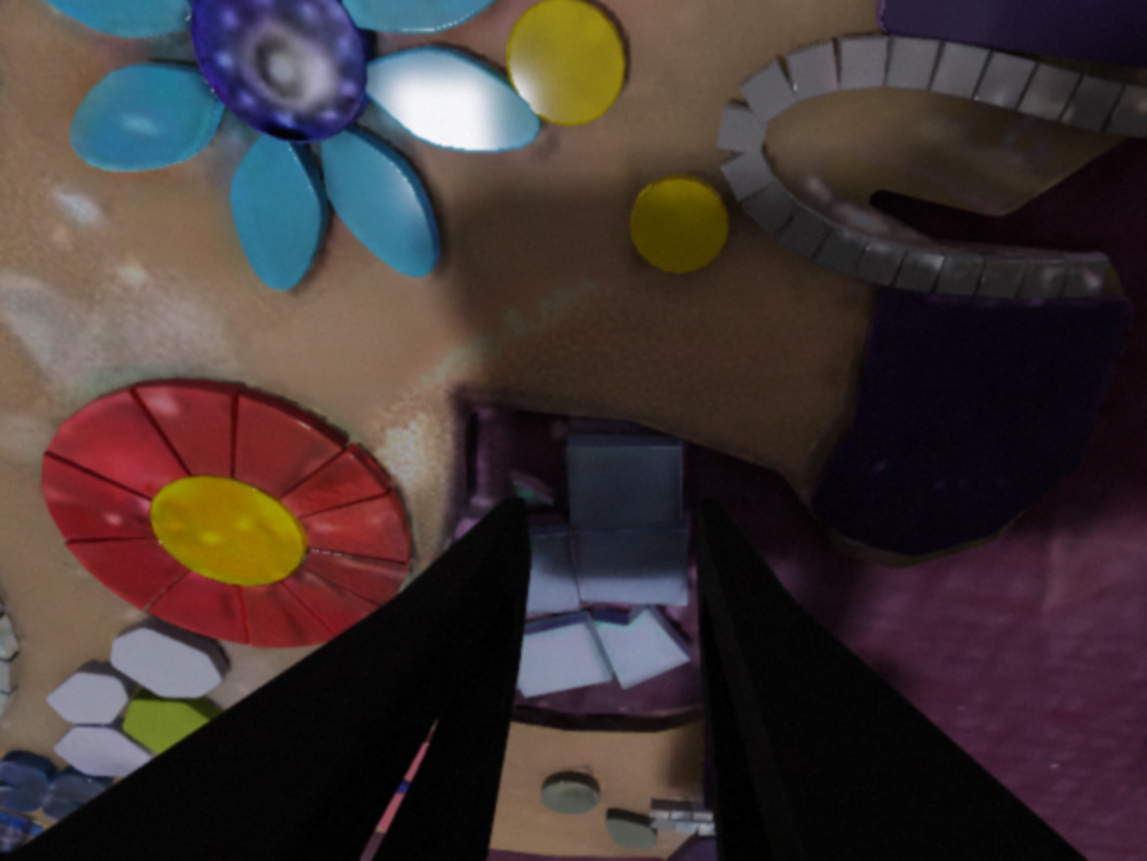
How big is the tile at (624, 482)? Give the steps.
Physical size ≈ 1.9 cm
Edges: (568, 482), (681, 482)
Apparent size = 681 - 568 = 113 px
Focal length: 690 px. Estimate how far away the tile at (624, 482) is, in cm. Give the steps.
Depth = focal length · physical size / apparent size = 690 · 1.9 / 113 = 11.6 cm
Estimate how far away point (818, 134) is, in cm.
8.7
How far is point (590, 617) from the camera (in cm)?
13.8
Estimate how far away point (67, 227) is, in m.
0.094
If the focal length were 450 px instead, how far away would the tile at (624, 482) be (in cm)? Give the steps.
Depth = focal length · physical size / apparent size = 450 · 1.9 / 113 = 7.6 cm
